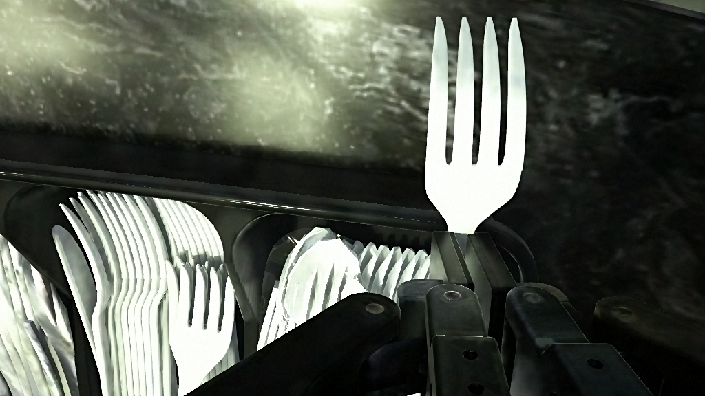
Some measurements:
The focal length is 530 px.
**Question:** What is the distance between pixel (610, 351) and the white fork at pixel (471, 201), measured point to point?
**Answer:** 63 millimeters

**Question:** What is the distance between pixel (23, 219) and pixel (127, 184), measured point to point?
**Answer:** 65 millimeters

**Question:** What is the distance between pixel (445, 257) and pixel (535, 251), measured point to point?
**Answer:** 135 millimeters

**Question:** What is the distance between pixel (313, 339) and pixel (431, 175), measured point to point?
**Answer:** 61 millimeters

